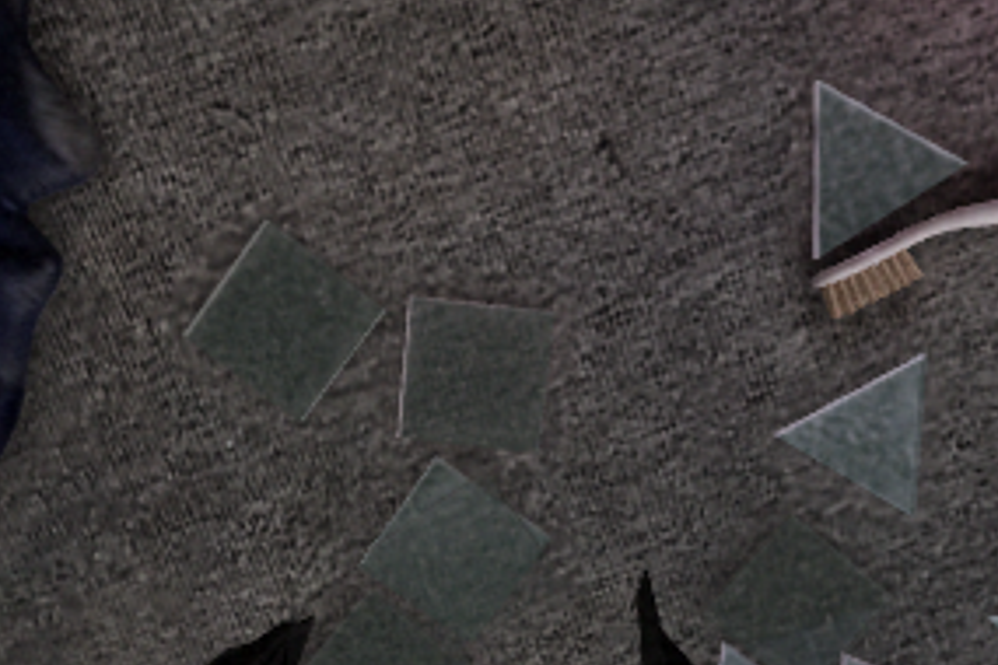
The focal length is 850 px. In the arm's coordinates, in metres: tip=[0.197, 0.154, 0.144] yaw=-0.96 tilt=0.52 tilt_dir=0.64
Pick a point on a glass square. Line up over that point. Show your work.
Glass square: pixel (271, 313)
Spot straight below the gripper: (535, 402)
Offset right in the picture ~ -0.091 m
Offset up in the picture ~ 0.031 m
Picture right, in the arm's axes = (cos(yaw), sin(yaw)) = (cos(-0.96), sin(-0.96)) = (0.574, -0.819)
Picture up, in the arm's axes = (-sin(yaw), cos(yaw)) = (0.819, 0.574)
Move = offset right * picture right + offset up * picture up = -0.091 * (0.574, -0.819) + 0.031 * (0.819, 0.574) = (-0.027, 0.092) m
Goal = tip + move = (0.197, 0.154) + (-0.027, 0.092) = (0.170, 0.246) m
Distance to move = sqrt((-0.027)**2 + 0.092**2) = 0.096 m
Lined up already (within 0.02 m)? 0.096 >= 0.02, so no
